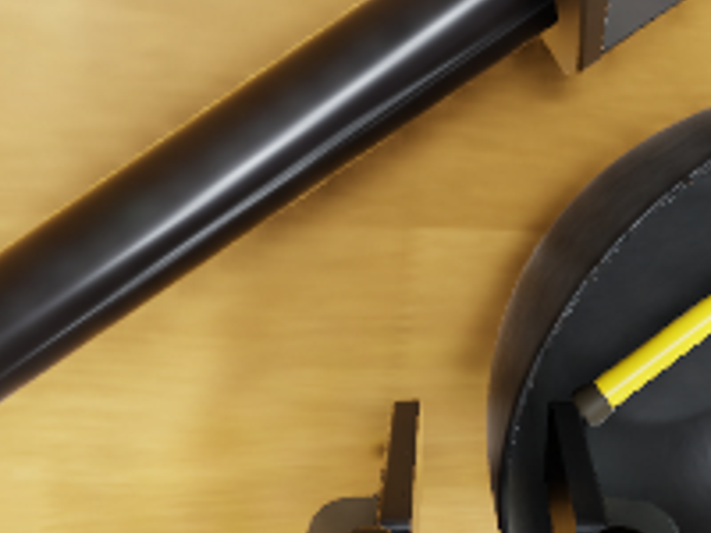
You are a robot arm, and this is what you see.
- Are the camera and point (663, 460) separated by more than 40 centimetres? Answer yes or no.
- No
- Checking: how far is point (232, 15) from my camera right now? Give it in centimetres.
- 17.3 centimetres
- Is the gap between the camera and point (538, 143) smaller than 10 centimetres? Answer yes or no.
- No
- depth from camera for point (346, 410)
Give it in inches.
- 9.0 inches
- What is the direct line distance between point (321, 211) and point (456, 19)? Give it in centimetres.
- 7.4 centimetres
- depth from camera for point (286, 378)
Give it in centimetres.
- 22.0 centimetres
